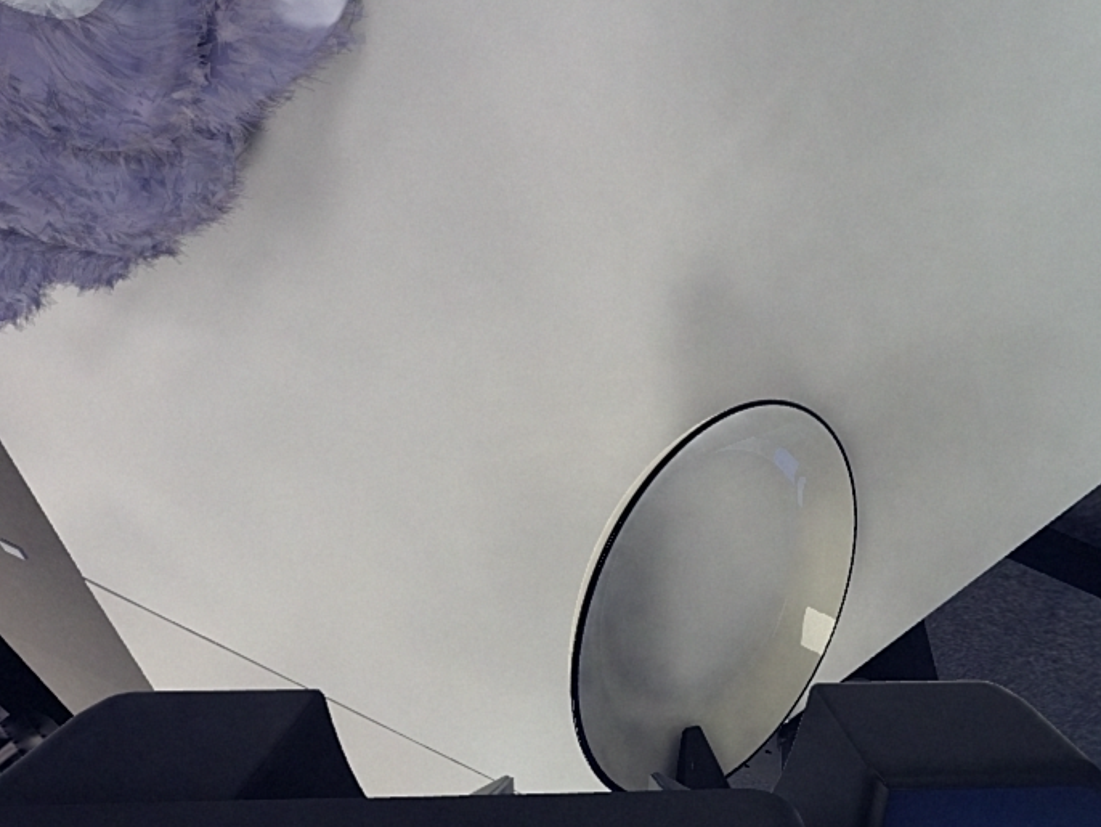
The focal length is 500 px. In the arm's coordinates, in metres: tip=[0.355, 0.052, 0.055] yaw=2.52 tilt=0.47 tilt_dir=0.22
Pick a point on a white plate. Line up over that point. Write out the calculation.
White plate: at (764, 514)
Where the gripper would land: (659, 536)
Gap right in the picture ~ 0.045 m
Gap up in the picture ~ -0.020 m, after correcting for the viewing angle (in raw pixels, the point is above the landing spot)
Picture right, in the arm's axes = (cos(yaw), sin(yaw)) = (cos(2.52), sin(2.52)) = (-0.813, 0.582)
Picture up, in the arm's axes = (-sin(yaw), cos(yaw)) = (-0.582, -0.813)
Move = gap right * picture right + gap up * picture up = 0.045 * (-0.813, 0.582) + (-0.020) * (-0.582, -0.813) = (-0.025, 0.042) m
New position = tip + move = (0.355, 0.052) + (-0.025, 0.042) = (0.330, 0.094) m
Distance to move = sqrt((-0.025)**2 + 0.042**2) = 0.049 m
Already lined up (within 0.02 m)? 0.049 >= 0.02, so no
